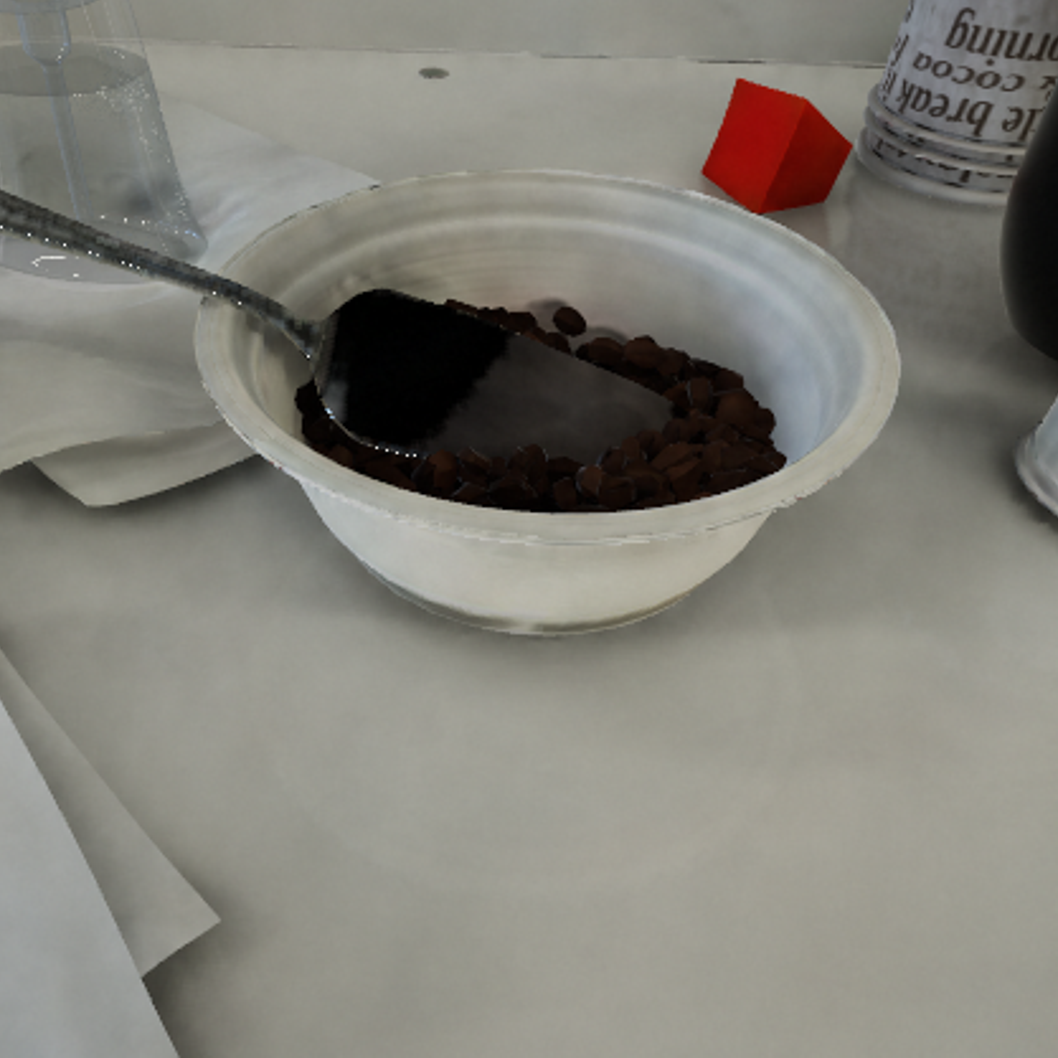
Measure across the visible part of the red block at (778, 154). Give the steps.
Physical size ≈ 5.0 cm
Edges: (718, 131), (836, 177)
Size in the image = √((836 - 718)² + (177 - 131)²) = 127 px
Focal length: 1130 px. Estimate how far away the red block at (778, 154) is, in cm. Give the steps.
Depth = focal length × physical size / size in the image = 1130 × 5.0 / 127 = 44.5 cm
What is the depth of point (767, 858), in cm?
21.0
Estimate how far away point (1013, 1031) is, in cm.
18.6
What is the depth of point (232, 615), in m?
0.256
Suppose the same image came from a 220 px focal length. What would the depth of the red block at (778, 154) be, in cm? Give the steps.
Depth = focal length × physical size / size in the image = 220 × 5.0 / 127 = 8.7 cm
